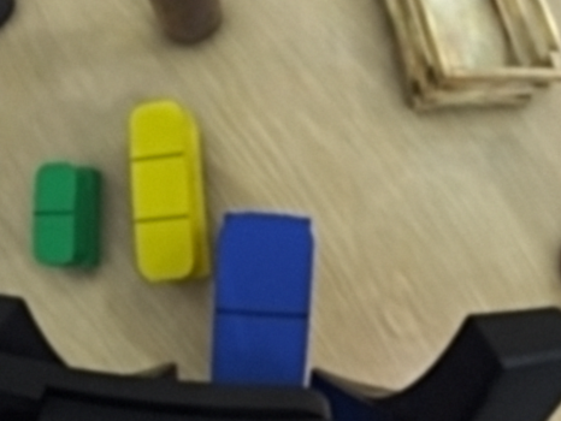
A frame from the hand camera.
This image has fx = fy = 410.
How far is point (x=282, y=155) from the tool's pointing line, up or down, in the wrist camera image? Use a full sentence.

In end-effector coordinates, the vertical delta from the gripper's pointing axis to point (x=282, y=155) is 1.5 inches up.

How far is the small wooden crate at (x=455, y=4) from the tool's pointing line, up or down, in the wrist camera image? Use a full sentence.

In end-effector coordinates, the vertical delta from the gripper's pointing axis to the small wooden crate at (x=455, y=4) is 5.9 inches up.

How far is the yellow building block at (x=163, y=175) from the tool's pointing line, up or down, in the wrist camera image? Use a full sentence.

In end-effector coordinates, the vertical delta from the gripper's pointing axis to the yellow building block at (x=163, y=175) is 2.0 inches up.

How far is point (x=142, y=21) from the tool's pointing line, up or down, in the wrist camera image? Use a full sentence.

In end-effector coordinates, the vertical delta from the gripper's pointing axis to point (x=142, y=21) is 5.1 inches up.

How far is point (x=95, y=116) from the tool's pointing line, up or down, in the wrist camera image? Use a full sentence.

In end-effector coordinates, the vertical delta from the gripper's pointing axis to point (x=95, y=116) is 2.6 inches up.

